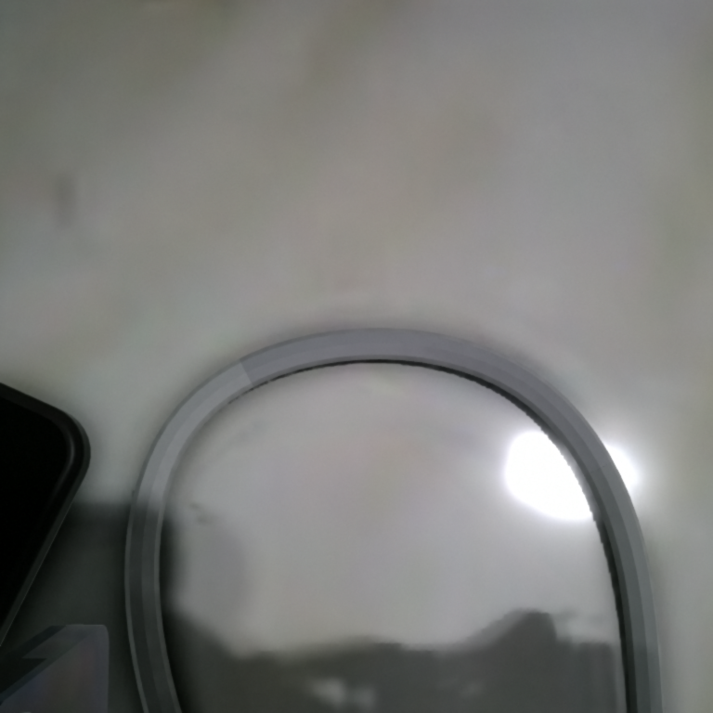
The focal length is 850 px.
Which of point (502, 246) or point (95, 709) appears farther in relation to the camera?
point (502, 246)

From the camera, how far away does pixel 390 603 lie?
6.74 inches

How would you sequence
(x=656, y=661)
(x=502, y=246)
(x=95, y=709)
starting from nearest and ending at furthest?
1. (x=95, y=709)
2. (x=656, y=661)
3. (x=502, y=246)

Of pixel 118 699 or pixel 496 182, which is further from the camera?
pixel 496 182

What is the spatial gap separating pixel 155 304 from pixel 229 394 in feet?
0.090

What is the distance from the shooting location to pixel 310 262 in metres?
0.185

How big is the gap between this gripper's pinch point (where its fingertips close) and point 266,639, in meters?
0.046

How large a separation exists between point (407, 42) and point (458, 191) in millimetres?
38

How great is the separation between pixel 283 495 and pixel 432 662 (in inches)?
1.75

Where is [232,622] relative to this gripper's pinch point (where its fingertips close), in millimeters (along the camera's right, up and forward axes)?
(-33, -4, 39)

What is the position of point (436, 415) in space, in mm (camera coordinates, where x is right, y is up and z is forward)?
(17, -12, 179)

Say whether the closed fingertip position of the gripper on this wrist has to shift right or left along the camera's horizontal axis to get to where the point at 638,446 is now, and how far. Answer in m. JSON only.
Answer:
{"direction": "right", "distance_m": 0.051}

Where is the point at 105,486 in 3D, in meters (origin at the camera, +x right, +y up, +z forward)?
(-0.052, -0.027, 0.175)

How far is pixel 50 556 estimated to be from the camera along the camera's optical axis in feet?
0.563

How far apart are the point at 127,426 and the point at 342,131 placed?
8.0 cm

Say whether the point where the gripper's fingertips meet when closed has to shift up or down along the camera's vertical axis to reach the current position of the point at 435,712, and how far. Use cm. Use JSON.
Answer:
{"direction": "down", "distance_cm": 2.1}

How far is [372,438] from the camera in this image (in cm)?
17.8

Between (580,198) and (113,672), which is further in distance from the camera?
(580,198)

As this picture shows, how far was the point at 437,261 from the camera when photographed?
186 mm

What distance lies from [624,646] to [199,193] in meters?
0.130

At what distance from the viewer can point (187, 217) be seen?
18.6 centimetres

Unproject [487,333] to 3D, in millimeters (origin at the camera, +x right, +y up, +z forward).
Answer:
(28, 5, 183)

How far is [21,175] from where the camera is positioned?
187mm

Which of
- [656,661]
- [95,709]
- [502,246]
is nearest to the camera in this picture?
[95,709]

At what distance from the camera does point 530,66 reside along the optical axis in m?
0.195

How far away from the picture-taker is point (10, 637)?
0.168 m

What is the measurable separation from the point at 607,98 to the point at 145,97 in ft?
0.344
